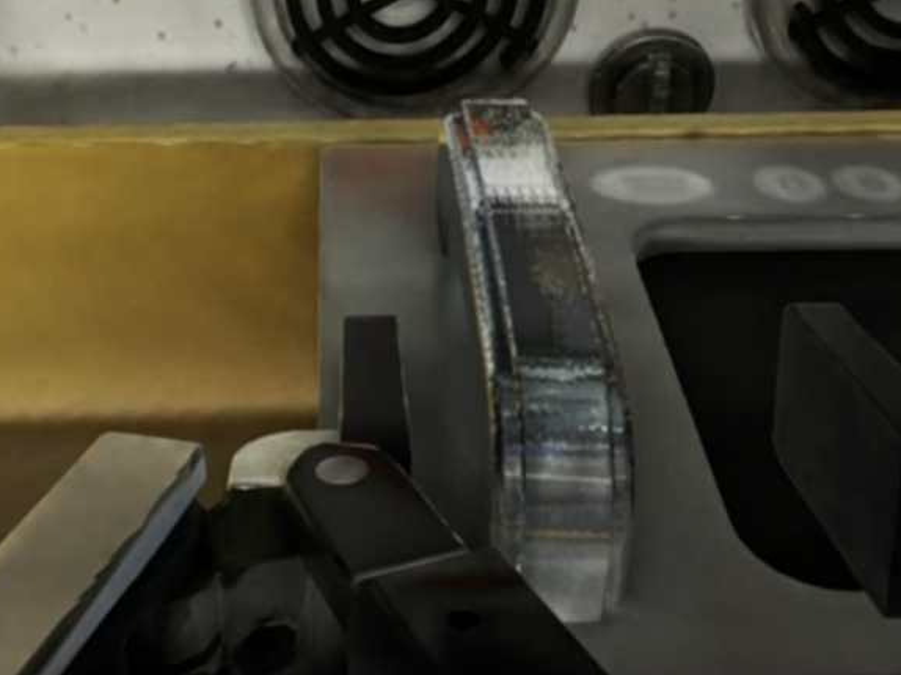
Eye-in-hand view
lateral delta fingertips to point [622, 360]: 1.5 centimeters to the right
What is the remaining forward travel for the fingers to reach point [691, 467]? 1.8 centimeters
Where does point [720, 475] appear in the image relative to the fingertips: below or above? Below
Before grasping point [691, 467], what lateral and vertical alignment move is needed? 2.1 centimeters to the right; 2.7 centimeters down
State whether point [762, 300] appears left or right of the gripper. Right
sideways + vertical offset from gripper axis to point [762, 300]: 4.8 centimeters to the right; 2.5 centimeters down
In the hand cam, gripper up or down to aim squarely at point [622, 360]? Down
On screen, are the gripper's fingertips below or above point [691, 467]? Above
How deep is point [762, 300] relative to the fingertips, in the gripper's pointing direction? 7.4 centimeters
